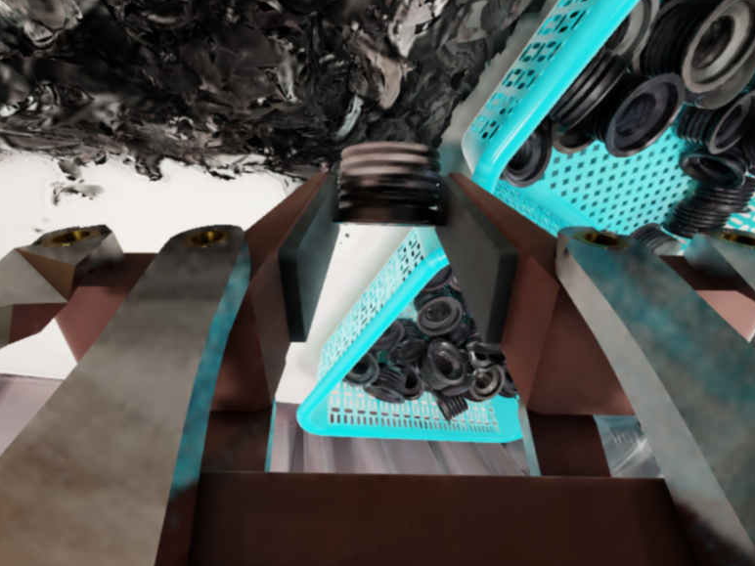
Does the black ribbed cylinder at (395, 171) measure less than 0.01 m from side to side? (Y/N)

N

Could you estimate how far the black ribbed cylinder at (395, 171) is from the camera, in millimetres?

The black ribbed cylinder at (395, 171) has a depth from the camera of 88 mm.

